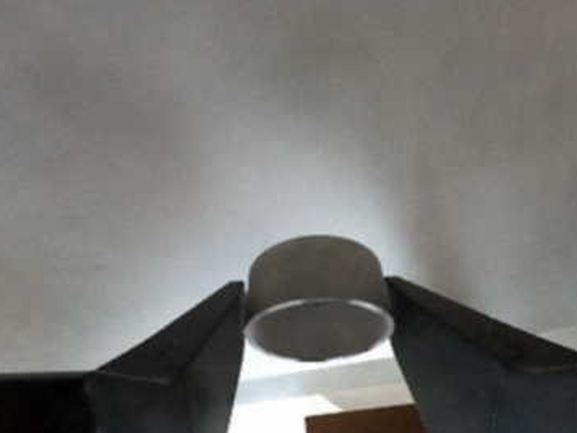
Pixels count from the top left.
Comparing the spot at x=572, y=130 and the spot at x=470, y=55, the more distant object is the spot at x=572, y=130.
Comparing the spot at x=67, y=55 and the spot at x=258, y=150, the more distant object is the spot at x=258, y=150.
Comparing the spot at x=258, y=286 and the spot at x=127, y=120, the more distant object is the spot at x=127, y=120.
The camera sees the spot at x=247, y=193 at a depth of 15cm.
